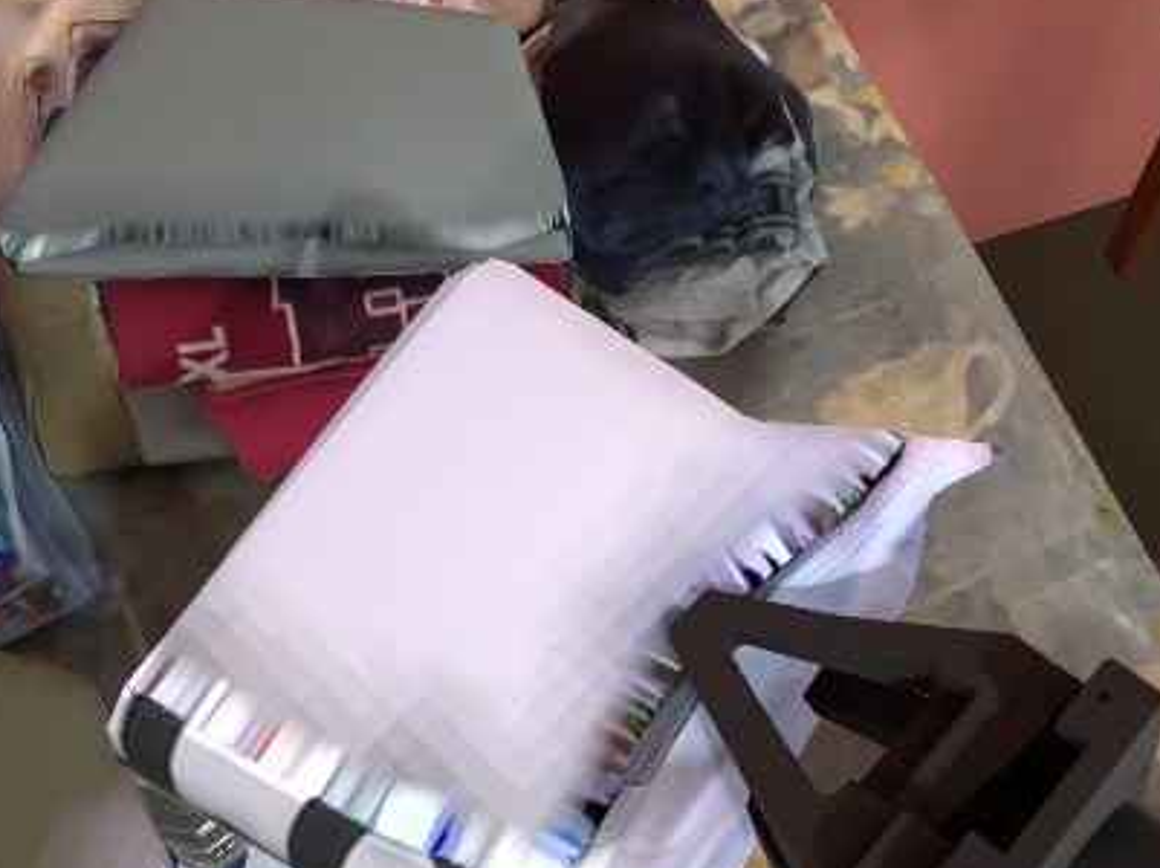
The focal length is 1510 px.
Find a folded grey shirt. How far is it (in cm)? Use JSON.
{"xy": [267, 149], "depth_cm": 68.7}
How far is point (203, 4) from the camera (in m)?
0.720
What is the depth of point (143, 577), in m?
0.718
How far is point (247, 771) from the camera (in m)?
0.334
